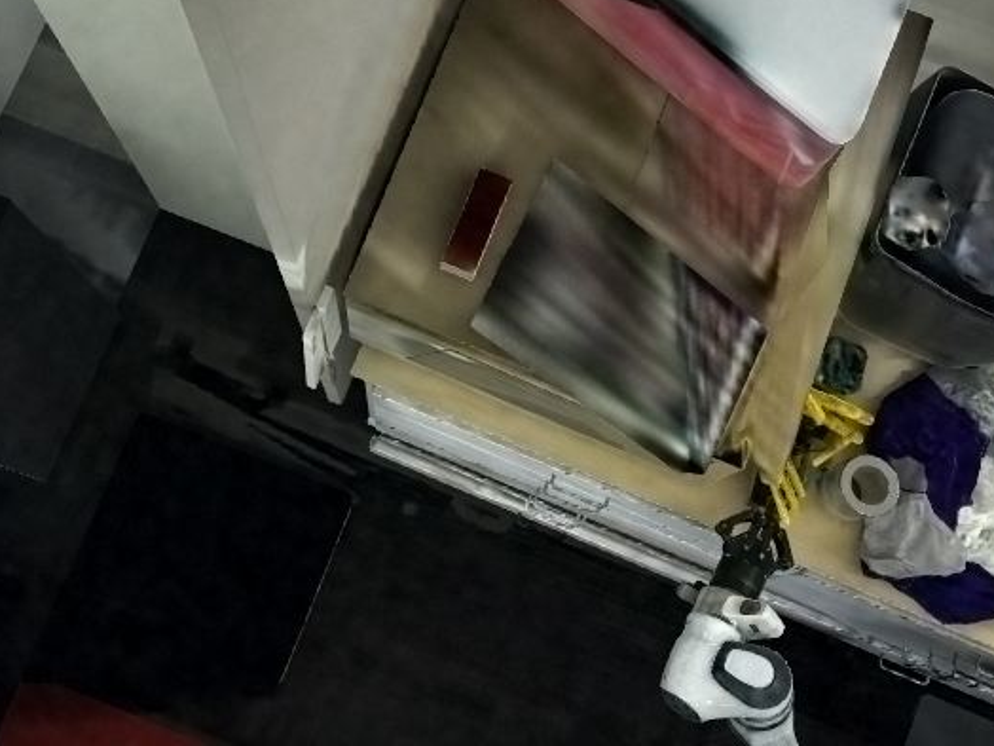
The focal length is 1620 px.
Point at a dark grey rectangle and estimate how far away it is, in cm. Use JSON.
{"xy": [640, 304], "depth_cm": 231.8}
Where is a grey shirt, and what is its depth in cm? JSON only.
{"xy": [913, 545], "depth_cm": 250.7}
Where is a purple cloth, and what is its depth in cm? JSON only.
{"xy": [938, 458], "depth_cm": 252.7}
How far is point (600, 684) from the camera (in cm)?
334.2
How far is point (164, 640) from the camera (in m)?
3.25
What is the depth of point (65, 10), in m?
2.31
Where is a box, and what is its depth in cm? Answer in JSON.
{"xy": [695, 183], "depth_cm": 237.2}
